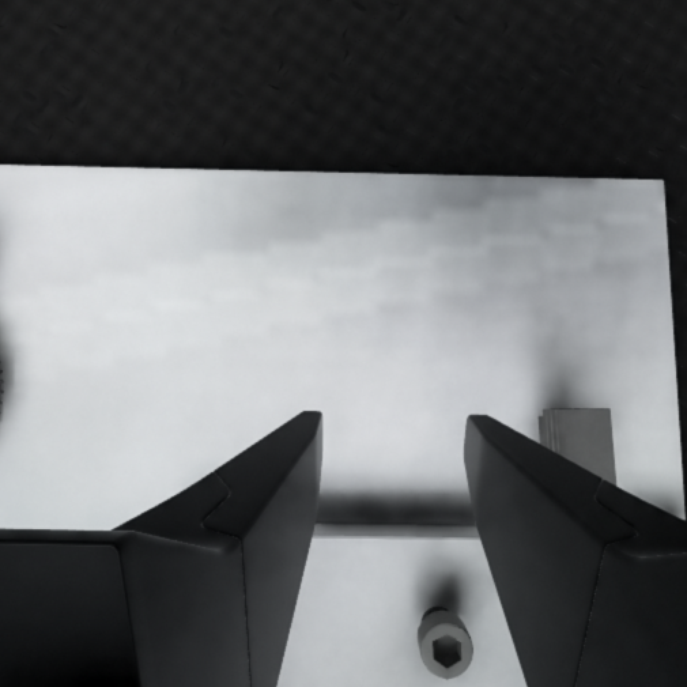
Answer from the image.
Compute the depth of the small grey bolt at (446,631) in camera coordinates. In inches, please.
~4.9 in
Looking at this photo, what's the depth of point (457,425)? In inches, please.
~6.2 in
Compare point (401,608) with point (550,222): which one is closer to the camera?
Point (401,608)
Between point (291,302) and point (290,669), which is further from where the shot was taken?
Point (291,302)
